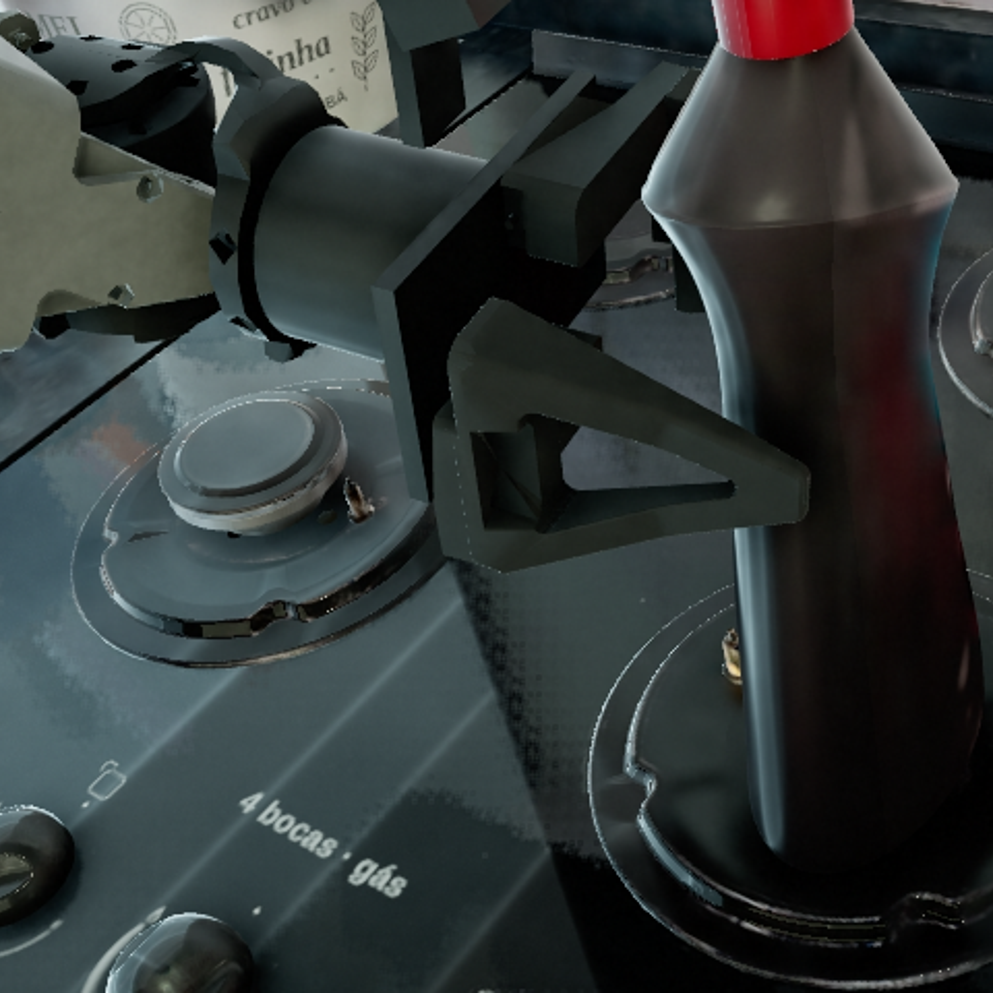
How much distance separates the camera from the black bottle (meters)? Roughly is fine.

I'd say 0.30 metres.

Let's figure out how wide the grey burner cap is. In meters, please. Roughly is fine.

0.07 metres wide.

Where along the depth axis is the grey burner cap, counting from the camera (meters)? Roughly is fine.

Roughly 0.57 metres from the viewpoint.

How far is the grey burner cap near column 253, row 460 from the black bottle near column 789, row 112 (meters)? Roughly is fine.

Looks like 0.32 metres.

